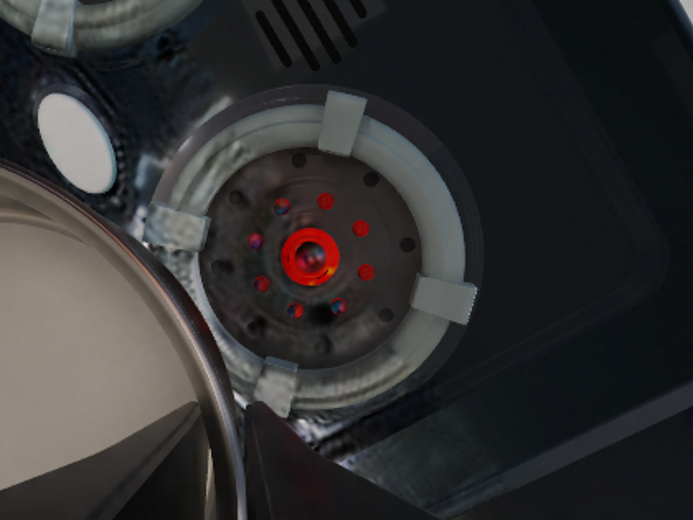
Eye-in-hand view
will need to grip the white stove button, how wide is it
[centimeters]
=> 1.6 centimetres
what depth is the white stove button at
[centimeters]
=> 18.2 centimetres
I'm curious how long the white stove button is. [centimeters]
=> 3.0 centimetres
